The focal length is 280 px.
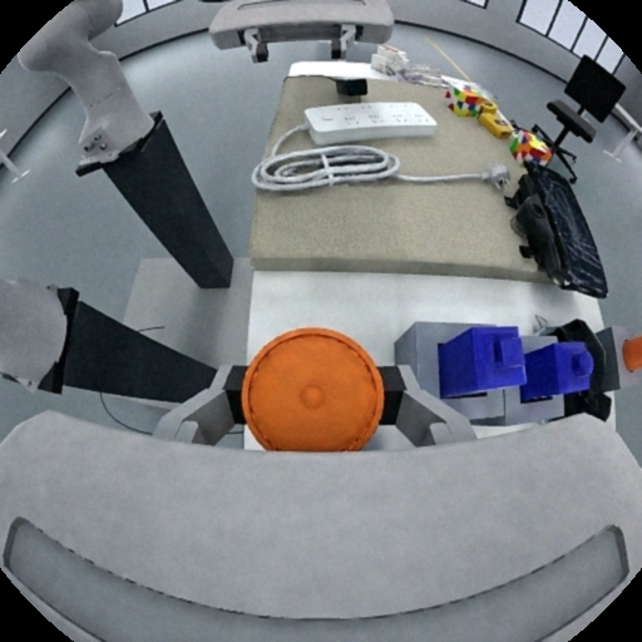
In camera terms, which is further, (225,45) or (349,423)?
(225,45)

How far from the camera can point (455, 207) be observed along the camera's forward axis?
33.4 cm

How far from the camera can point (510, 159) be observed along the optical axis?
383mm

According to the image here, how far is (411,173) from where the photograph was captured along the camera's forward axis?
0.35 meters

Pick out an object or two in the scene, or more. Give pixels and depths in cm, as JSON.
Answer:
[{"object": "blue block", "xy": [490, 361], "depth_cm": 16.2}, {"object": "white power strip", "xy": [320, 126], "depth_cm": 35.0}, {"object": "orange cylinder", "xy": [307, 375], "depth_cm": 8.8}, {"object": "black power adapter plug", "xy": [350, 88], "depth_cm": 38.3}, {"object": "yellow tape measure", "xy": [500, 131], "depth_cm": 38.4}]

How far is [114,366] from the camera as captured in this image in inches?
16.75

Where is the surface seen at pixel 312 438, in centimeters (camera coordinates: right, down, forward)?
(-0.3, 3.7, 8.2)

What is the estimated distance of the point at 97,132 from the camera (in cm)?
36.5

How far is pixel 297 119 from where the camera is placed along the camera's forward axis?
0.40m

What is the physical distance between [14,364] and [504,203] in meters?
0.77

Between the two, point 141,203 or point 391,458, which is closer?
point 391,458

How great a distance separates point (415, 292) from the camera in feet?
1.10

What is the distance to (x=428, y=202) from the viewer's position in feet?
1.10

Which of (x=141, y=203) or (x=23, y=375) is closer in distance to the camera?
(x=23, y=375)

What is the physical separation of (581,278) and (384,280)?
267 millimetres

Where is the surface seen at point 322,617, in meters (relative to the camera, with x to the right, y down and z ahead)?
(0.000, 0.047, 0.026)

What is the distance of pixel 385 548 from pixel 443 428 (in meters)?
0.04

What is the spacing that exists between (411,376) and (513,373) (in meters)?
0.12
